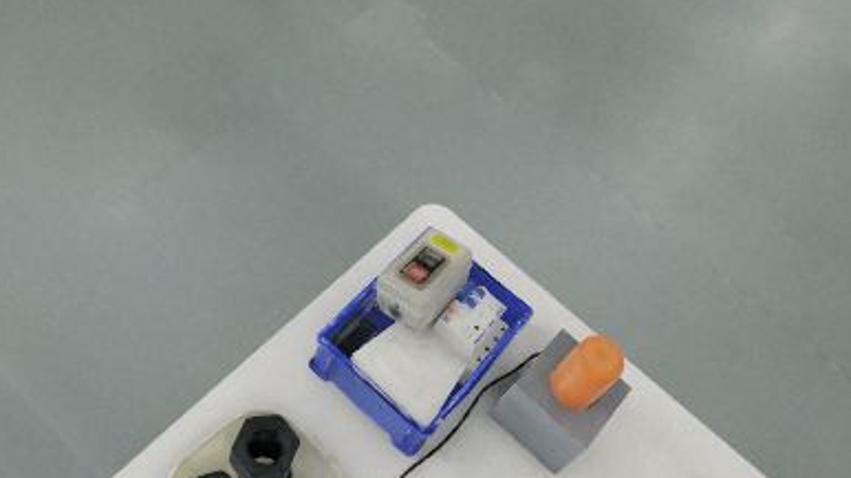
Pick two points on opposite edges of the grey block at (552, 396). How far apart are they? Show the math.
Physical span ≈ 8.9 cm
Edge pixels: (524, 372), (597, 434)
Apparent span = √((597 - 524)² + (434 - 372)²) = 96 px
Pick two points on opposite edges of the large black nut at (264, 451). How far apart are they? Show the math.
Physical span ≈ 5.4 cm
Edge pixels: (236, 437), (291, 464)
Apparent span = √((291 - 236)² + (464 - 437)²) = 61 px
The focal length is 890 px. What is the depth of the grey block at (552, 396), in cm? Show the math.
Distance from the camera = focal length × physical span / apparent span = 890 × 8.9 / 96 = 82.5 cm
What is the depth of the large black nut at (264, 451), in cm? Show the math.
Distance from the camera = focal length × physical span / apparent span = 890 × 5.4 / 61 = 78.8 cm
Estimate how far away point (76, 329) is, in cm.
165.0
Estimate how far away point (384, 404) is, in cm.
83.9
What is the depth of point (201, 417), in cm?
85.0
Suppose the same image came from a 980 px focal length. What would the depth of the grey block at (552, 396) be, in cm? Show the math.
Distance from the camera = focal length × physical span / apparent span = 980 × 8.9 / 96 = 90.9 cm
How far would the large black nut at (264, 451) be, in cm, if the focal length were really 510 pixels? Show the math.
Distance from the camera = focal length × physical span / apparent span = 510 × 5.4 / 61 = 45.1 cm
